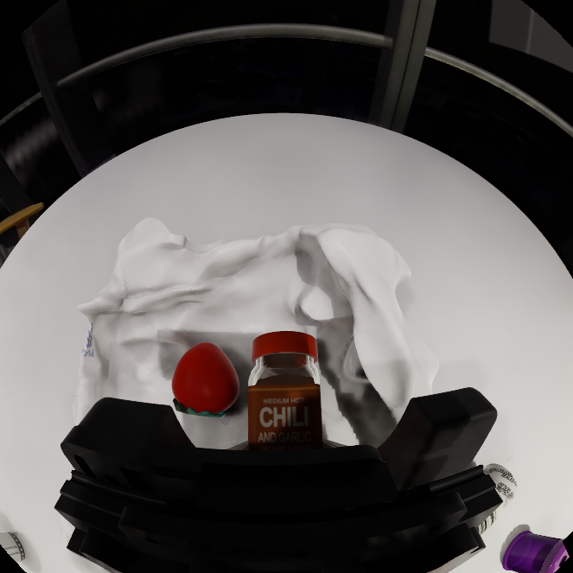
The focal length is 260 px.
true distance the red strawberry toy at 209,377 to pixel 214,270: 68 mm
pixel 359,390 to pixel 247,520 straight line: 148 mm
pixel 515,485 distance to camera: 94 mm
